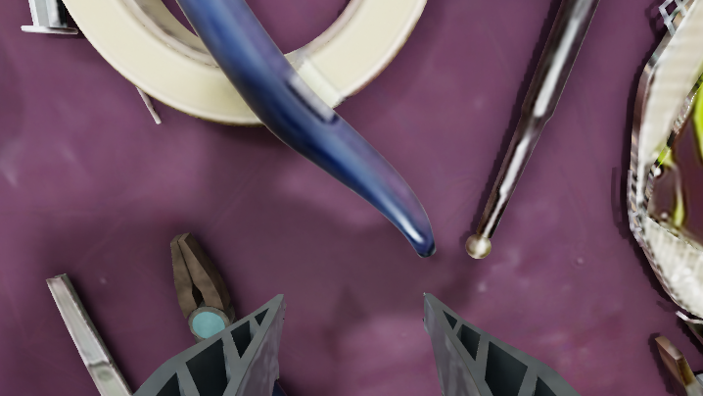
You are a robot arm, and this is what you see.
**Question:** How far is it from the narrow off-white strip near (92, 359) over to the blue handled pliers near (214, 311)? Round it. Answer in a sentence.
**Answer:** I'd say 6cm.

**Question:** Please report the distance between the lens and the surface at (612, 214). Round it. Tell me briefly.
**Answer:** Looks like 17cm.

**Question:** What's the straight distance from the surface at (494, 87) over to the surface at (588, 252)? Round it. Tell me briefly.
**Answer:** Somewhere around 8cm.

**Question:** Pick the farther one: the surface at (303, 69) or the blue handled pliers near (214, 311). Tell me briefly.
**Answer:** Farther: the blue handled pliers near (214, 311)

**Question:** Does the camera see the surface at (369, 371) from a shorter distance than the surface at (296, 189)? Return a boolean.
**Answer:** False

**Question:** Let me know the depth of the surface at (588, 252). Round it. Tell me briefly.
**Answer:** Roughly 18cm from the viewpoint.

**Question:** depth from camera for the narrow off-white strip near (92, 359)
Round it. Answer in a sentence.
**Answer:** The narrow off-white strip near (92, 359) sits about 19cm away.

